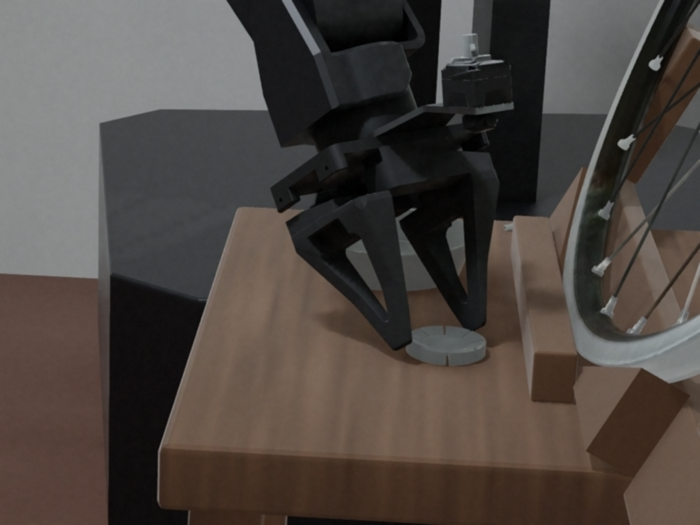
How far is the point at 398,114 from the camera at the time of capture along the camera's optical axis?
3.402ft

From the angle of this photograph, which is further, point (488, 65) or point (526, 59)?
point (526, 59)

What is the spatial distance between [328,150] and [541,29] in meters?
0.765

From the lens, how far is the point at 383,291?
101.8 centimetres

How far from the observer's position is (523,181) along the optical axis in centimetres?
177.5

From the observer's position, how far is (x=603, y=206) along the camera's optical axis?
1.166m

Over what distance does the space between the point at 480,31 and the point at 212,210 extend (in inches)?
11.19

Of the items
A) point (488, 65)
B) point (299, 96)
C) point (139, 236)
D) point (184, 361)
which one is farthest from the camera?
point (139, 236)

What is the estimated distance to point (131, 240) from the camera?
1.621m

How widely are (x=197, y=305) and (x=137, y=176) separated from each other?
13.58 inches

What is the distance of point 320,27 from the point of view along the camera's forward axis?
1035 mm

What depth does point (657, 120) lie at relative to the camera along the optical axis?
1.119 meters

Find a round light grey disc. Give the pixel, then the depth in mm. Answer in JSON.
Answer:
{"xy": [437, 348], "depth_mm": 1034}

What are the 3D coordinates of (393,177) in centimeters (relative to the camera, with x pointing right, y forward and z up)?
(2.2, 101.4, 4.2)

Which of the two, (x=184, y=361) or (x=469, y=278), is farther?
(x=184, y=361)

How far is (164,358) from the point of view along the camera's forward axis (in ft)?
4.998

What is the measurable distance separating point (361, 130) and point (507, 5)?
2.367ft

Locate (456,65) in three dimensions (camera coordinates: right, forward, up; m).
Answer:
(0.051, 0.979, 0.095)
